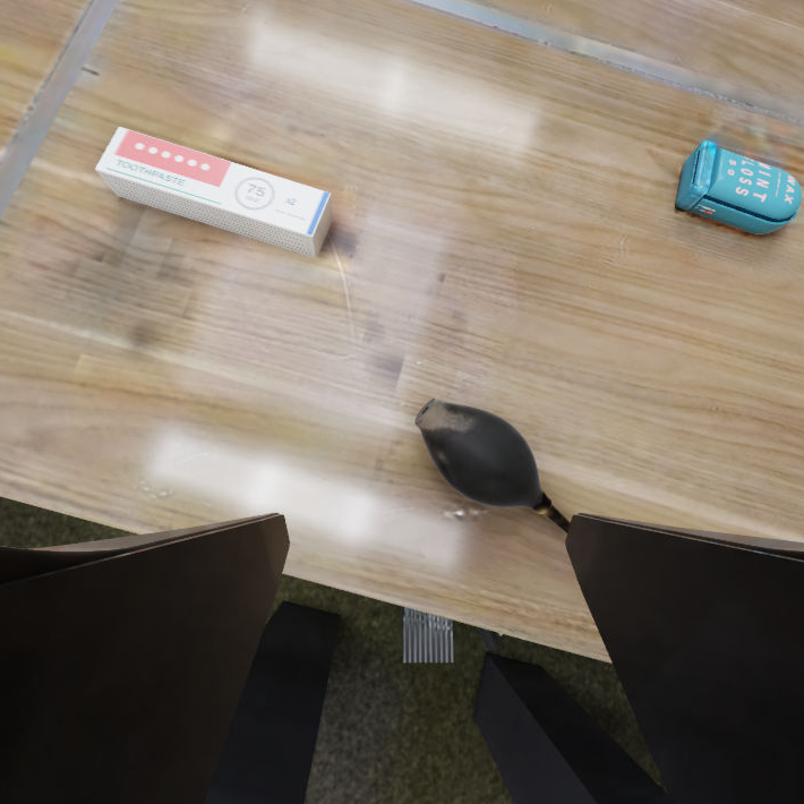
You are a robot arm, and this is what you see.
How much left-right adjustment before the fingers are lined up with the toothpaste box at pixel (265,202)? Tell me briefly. For the toothpaste box at pixel (265,202): 100 mm left.
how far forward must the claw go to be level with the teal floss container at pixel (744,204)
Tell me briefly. Close to 283 mm.
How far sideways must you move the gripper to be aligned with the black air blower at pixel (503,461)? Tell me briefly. Probably 48 mm right.
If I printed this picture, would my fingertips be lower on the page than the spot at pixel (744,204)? Yes.
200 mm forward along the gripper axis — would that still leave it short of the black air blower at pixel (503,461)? no
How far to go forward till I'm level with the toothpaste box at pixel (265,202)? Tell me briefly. 240 mm.
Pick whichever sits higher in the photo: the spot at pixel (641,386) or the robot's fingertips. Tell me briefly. In the photo, the spot at pixel (641,386) appears higher than the robot's fingertips.
